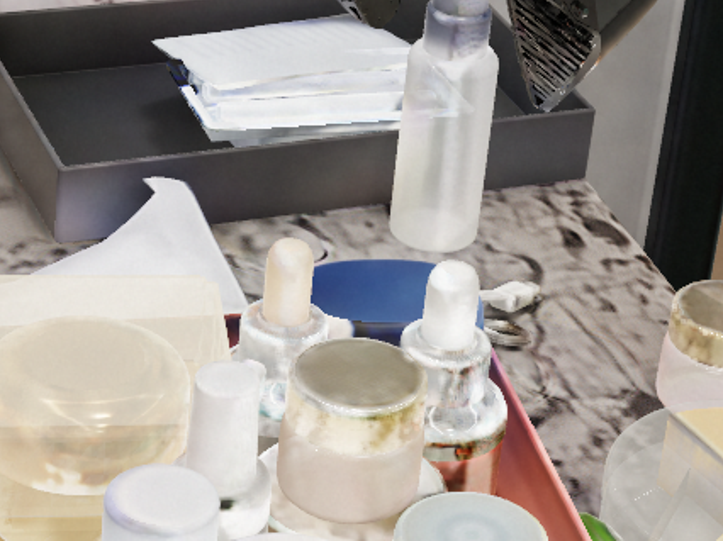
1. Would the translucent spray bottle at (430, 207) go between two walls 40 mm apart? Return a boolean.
true
